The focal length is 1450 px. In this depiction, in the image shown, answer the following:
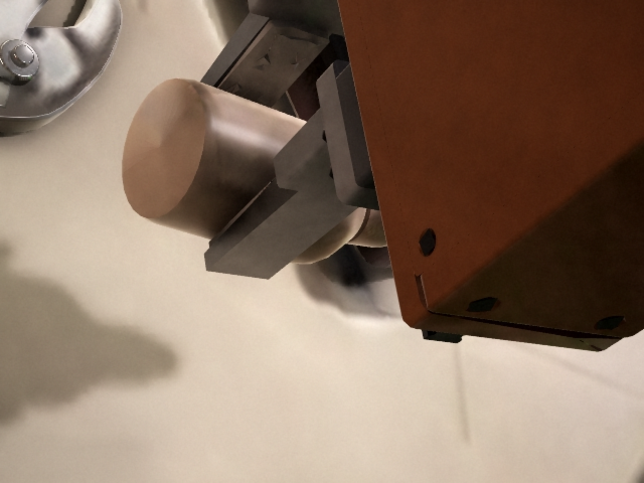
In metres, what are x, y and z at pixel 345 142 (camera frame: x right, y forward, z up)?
(0.004, 0.257, 0.018)

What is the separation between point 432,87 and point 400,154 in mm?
12

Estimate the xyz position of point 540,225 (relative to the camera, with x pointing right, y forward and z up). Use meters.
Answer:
(0.031, 0.206, 0.002)

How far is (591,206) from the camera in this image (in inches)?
8.01

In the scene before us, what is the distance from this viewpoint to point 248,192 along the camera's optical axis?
1.026ft

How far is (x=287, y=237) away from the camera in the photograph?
0.31m

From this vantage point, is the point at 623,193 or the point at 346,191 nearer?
the point at 623,193

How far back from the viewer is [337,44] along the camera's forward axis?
0.44 m

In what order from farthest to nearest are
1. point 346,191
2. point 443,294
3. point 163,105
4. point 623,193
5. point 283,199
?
1. point 163,105
2. point 283,199
3. point 346,191
4. point 443,294
5. point 623,193

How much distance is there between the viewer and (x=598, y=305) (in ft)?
0.77

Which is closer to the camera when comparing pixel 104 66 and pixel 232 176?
pixel 232 176

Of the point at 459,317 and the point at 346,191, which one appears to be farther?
the point at 346,191

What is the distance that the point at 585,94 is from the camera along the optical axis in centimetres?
20.0

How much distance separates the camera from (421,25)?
236mm

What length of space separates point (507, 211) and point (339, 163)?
0.05 m

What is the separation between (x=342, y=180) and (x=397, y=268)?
0.096 ft

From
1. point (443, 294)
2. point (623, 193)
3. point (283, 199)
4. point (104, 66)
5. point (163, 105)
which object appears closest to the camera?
point (623, 193)

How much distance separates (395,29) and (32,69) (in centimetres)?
15.3

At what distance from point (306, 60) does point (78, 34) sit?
94 mm

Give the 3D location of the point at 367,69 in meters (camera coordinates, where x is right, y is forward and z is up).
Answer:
(0.008, 0.248, 0.029)

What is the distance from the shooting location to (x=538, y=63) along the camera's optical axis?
0.21 metres

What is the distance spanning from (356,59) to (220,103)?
6.6 cm

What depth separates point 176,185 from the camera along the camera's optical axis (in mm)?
307
